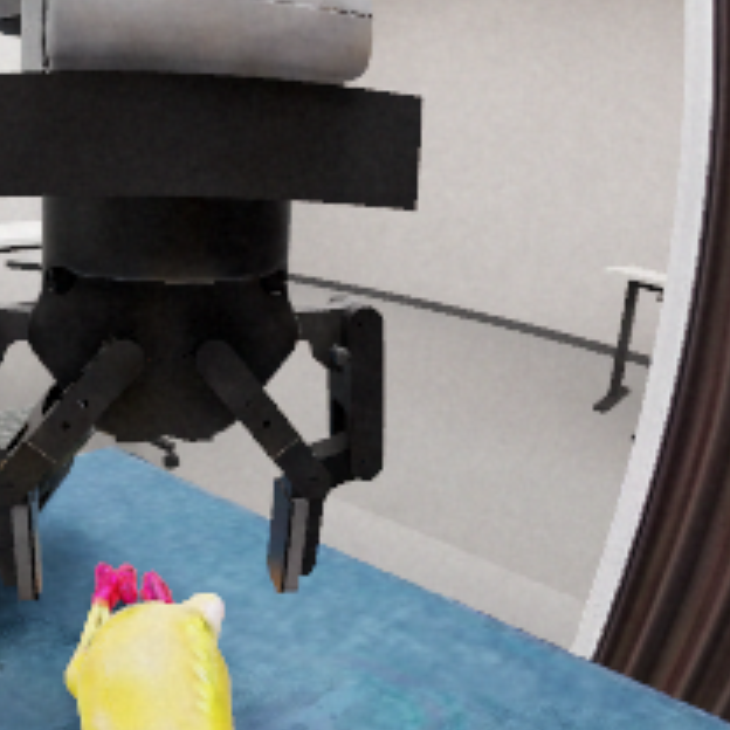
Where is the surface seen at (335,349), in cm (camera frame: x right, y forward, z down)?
(-0.9, 23.3, -0.5)

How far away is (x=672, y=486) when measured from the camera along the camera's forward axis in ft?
1.663

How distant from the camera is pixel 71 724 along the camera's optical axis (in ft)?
0.957

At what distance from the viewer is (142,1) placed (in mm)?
117

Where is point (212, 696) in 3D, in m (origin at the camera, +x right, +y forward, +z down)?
(-0.056, 0.259, 0.130)

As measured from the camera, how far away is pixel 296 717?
1.080ft

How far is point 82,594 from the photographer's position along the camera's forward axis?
1.306ft

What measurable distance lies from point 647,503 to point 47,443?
1.520 feet

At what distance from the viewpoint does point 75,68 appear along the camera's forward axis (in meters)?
0.130

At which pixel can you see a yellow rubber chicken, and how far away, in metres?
(142, 686), 0.250 metres

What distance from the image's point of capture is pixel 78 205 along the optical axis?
17.6 centimetres

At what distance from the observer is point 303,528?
243mm
